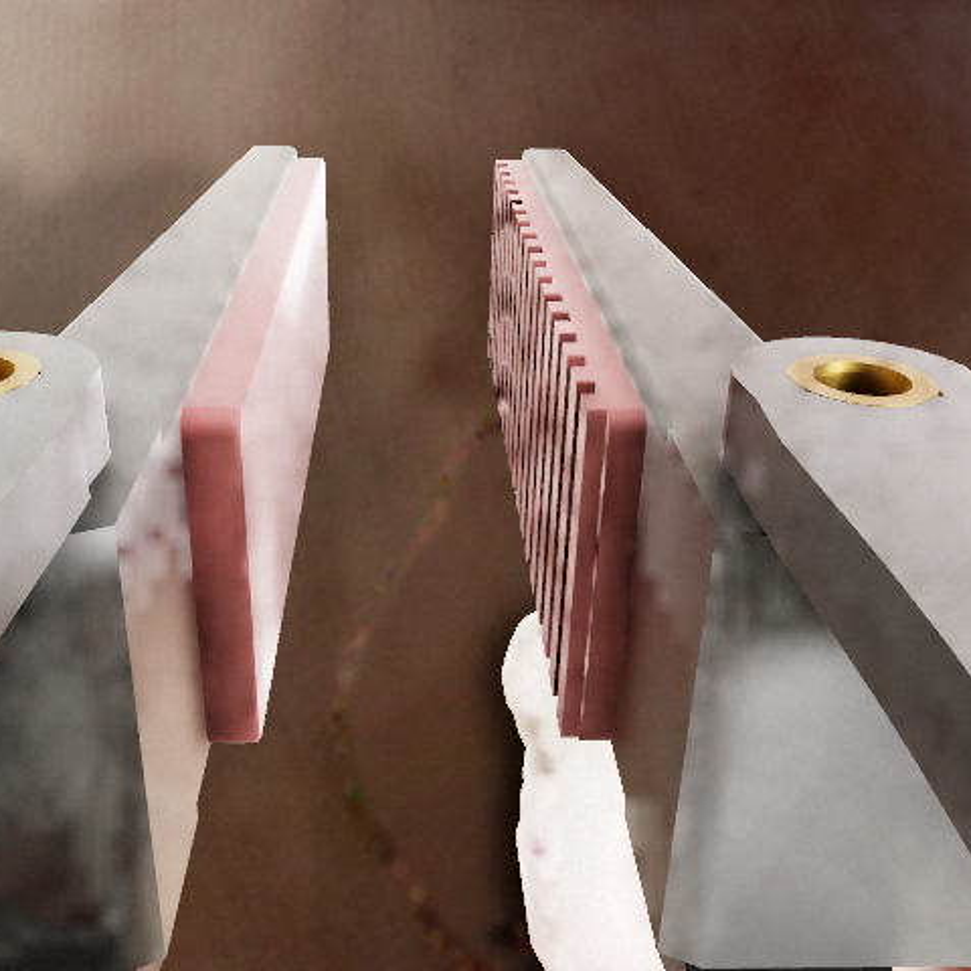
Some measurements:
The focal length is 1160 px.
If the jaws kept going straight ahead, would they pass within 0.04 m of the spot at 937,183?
No.

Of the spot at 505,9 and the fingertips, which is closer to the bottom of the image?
The fingertips.

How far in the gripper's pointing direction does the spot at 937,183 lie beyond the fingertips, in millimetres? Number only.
53

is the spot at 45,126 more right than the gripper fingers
No.

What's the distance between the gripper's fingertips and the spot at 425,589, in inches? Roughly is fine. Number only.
2

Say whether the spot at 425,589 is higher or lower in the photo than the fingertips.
Lower.

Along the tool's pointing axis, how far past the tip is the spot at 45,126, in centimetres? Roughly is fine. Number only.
6

